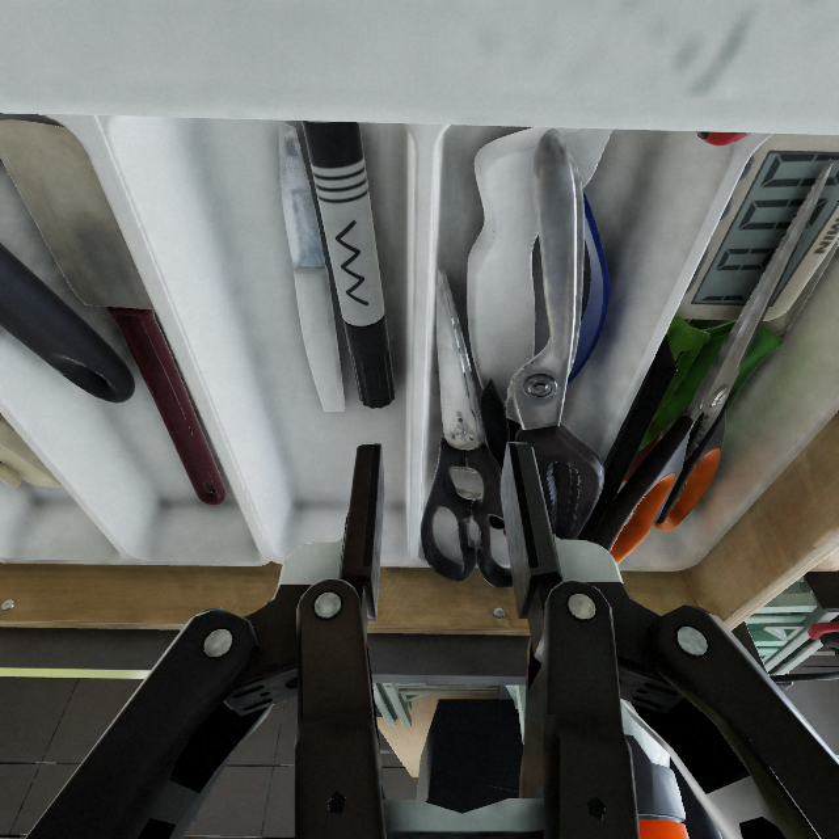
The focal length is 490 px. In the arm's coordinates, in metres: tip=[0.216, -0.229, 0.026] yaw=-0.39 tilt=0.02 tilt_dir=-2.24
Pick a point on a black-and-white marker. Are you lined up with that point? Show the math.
Black-and-white marker: pixel (337, 144)
Going straight down, the gripper lands at: (435, 265)
Gap right in the image ~ -0.034 m
Gap up in the image ~ 0.048 m
Image right, in the arm's axes = (cos(yaw), sin(yaw)) = (cos(-0.39), sin(-0.39)) = (0.925, -0.380)
Image up, in the arm's axes = (-sin(yaw), cos(yaw)) = (0.380, 0.925)
Move = gap right * image right + gap up * image up = -0.034 * (0.925, -0.380) + 0.048 * (0.380, 0.925) = (-0.013, 0.057) m
New position = tip + move = (0.216, -0.229) + (-0.013, 0.057) = (0.203, -0.172) m
Distance to move = sqrt((-0.013)**2 + 0.057**2) = 0.058 m
Lined up (within 0.02 m)? 0.058 >= 0.02, so no
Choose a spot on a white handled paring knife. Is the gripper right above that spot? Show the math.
White handled paring knife: pixel (300, 227)
Going straight down, the gripper lands at: (435, 265)
Gap right in the image ~ -0.055 m
Gap up in the image ~ 0.013 m
Image right, in the arm's axes = (cos(yaw), sin(yaw)) = (cos(-0.39), sin(-0.39)) = (0.925, -0.380)
Image up, in the arm's axes = (-sin(yaw), cos(yaw)) = (0.380, 0.925)
Move = gap right * image right + gap up * image up = -0.055 * (0.925, -0.380) + 0.013 * (0.380, 0.925) = (-0.046, 0.033) m
New position = tip + move = (0.216, -0.229) + (-0.046, 0.033) = (0.170, -0.196) m
Distance to move = sqrt((-0.046)**2 + 0.033**2) = 0.057 m
Lined up (within 0.02 m)? 0.057 >= 0.02, so no
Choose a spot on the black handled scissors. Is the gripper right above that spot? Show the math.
Black handled scissors: pixel (544, 384)
Going straight down, the gripper lands at: (435, 265)
Gap right in the image ~ 0.047 m
Gap up in the image ~ -0.037 m
Image right, in the arm's axes = (cos(yaw), sin(yaw)) = (cos(-0.39), sin(-0.39)) = (0.925, -0.380)
Image up, in the arm's axes = (-sin(yaw), cos(yaw)) = (0.380, 0.925)
Move = gap right * image right + gap up * image up = 0.047 * (0.925, -0.380) + (-0.037) * (0.380, 0.925) = (0.029, -0.052) m
New position = tip + move = (0.216, -0.229) + (0.029, -0.052) = (0.245, -0.281) m
Distance to move = sqrt(0.029**2 + (-0.052)**2) = 0.060 m
Lined up (within 0.02 m)? 0.060 >= 0.02, so no
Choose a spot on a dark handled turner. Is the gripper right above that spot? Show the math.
Dark handled turner: pixel (34, 315)
Going straight down, the gripper lands at: (435, 265)
Gap right in the image ~ -0.161 m
Gap up in the image ~ -0.009 m
Image right, in the arm's axes = (cos(yaw), sin(yaw)) = (cos(-0.39), sin(-0.39)) = (0.925, -0.380)
Image up, in the arm's axes = (-sin(yaw), cos(yaw)) = (0.380, 0.925)
Move = gap right * image right + gap up * image up = -0.161 * (0.925, -0.380) + (-0.009) * (0.380, 0.925) = (-0.152, 0.053) m
New position = tip + move = (0.216, -0.229) + (-0.152, 0.053) = (0.064, -0.176) m
Distance to move = sqrt((-0.152)**2 + 0.053**2) = 0.161 m
Lined up (within 0.02 m)? 0.161 >= 0.02, so no
